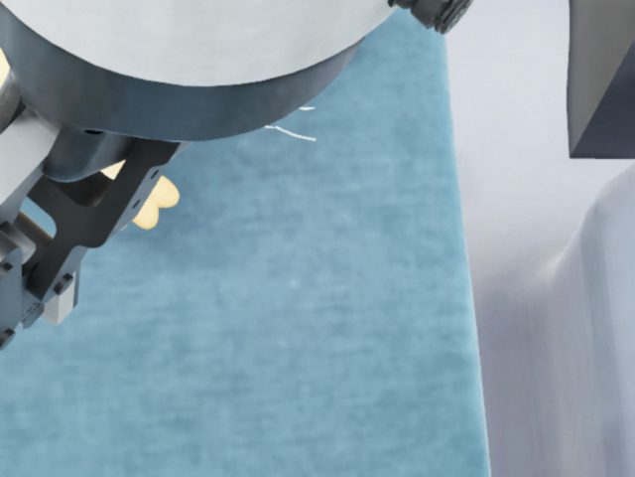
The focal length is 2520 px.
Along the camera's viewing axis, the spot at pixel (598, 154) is 115.1 cm out.
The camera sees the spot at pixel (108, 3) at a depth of 37.5 cm.
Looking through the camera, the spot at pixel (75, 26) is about 38.9 cm away.
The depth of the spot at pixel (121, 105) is 43.3 cm.
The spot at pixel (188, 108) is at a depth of 43.1 cm.
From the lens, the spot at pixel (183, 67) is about 39.4 cm away.
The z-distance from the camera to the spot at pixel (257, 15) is 37.5 cm.
